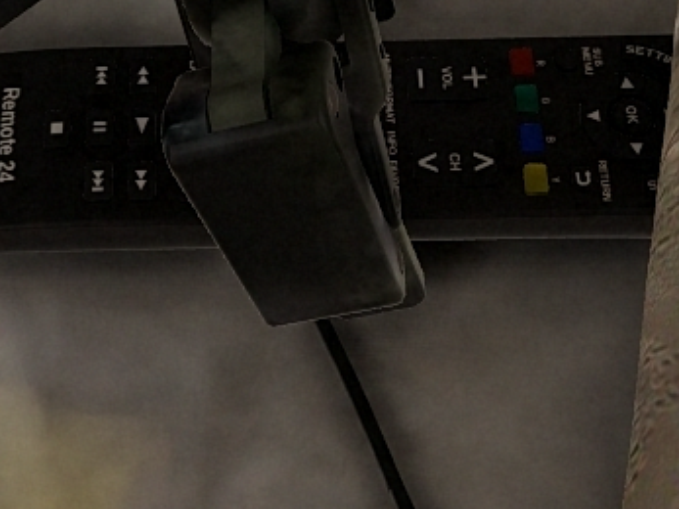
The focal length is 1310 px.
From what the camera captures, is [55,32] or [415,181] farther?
[55,32]

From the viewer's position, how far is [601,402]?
0.302 m

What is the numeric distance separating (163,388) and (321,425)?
38 mm

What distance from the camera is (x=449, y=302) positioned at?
0.315 metres

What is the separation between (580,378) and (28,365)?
0.128 meters

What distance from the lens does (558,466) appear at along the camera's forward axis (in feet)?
0.961

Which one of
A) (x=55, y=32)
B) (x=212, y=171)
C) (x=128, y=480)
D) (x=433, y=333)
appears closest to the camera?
(x=212, y=171)

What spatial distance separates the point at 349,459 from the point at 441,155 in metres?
0.073

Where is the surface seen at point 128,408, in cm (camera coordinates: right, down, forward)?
(-4.8, 3.5, 29.7)

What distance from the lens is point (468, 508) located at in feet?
0.940

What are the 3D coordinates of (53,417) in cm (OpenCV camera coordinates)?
(-6.5, 3.7, 29.4)

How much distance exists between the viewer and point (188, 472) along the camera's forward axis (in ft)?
0.953

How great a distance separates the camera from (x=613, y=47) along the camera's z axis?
1.061 feet

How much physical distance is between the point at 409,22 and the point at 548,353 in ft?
0.341

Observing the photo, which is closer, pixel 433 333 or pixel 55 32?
pixel 433 333

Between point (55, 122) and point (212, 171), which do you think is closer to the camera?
point (212, 171)

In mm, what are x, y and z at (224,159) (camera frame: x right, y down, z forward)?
(-18, -15, 206)

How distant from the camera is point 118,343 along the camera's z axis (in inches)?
11.98

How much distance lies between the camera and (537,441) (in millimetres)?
296

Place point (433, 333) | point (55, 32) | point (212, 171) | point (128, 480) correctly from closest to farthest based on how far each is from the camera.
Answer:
point (212, 171) → point (128, 480) → point (433, 333) → point (55, 32)

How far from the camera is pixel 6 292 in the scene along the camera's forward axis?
307mm

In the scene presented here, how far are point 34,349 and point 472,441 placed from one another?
0.338 feet

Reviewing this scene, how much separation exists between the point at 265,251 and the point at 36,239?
93 mm
